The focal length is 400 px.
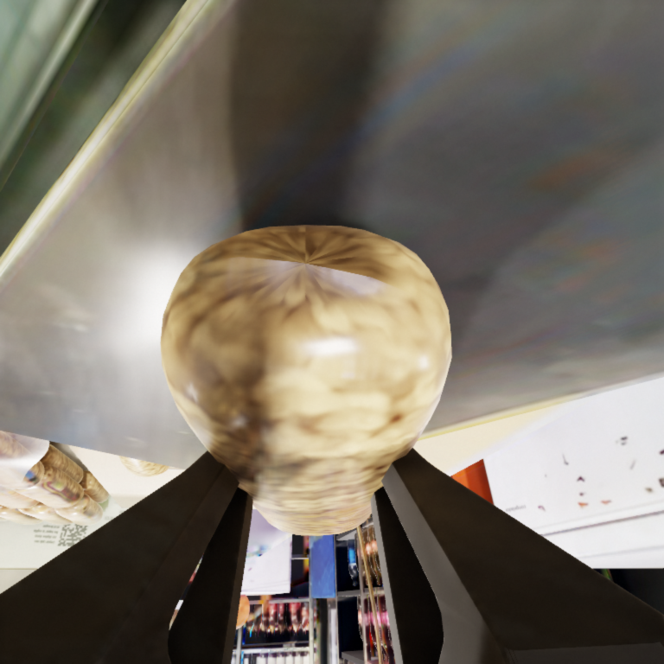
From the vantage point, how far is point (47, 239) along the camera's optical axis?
81mm

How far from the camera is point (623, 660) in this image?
37 millimetres

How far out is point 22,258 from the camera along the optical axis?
0.086 meters

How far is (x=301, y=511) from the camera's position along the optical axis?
109mm

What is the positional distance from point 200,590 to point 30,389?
0.098m

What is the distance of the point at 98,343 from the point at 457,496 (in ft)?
0.338

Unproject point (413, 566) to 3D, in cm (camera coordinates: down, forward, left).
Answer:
(5.2, 8.9, -1.8)

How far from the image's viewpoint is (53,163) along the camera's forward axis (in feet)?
0.288

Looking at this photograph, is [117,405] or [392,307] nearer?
[392,307]

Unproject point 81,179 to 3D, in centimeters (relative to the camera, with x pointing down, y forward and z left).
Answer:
(-2.7, 7.0, 4.4)

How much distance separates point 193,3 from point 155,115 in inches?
0.63

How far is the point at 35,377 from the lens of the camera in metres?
0.130

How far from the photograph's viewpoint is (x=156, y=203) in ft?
0.245

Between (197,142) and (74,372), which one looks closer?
(197,142)

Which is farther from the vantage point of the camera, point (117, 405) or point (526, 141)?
point (117, 405)

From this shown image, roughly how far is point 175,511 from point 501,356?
104 mm

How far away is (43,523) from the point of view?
712 millimetres
